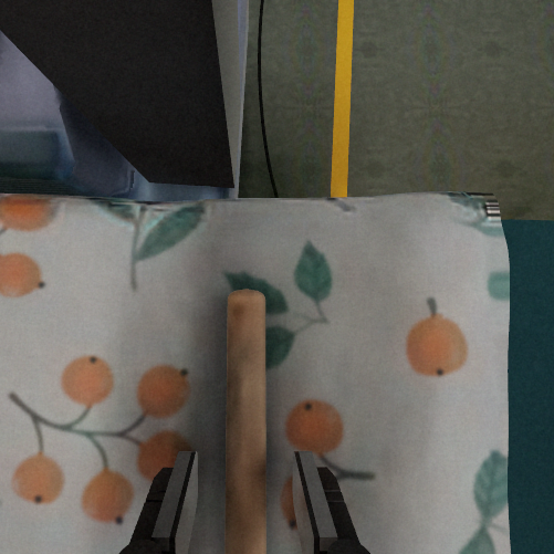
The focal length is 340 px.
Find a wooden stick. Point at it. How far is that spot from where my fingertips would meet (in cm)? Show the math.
Where the fingertips would meet: pixel (245, 484), depth: about 12.5 cm
Wooden stick: pixel (240, 464), depth: about 12.5 cm
Ahead = object depth - fingertip depth = 12.5 - 12.5 = 0.0 cm
Right of the fingertips: about -0.2 cm
Down from the fingertips: about -0.8 cm
Straight-line distance = sqrt(ahead^2 + right^2 + down^2) = sqrt(0.0^2 + (-0.2)^2 + (-0.8)^2) = 0.8 cm
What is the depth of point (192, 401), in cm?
14.3
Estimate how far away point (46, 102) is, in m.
0.362
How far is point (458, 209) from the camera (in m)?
0.150
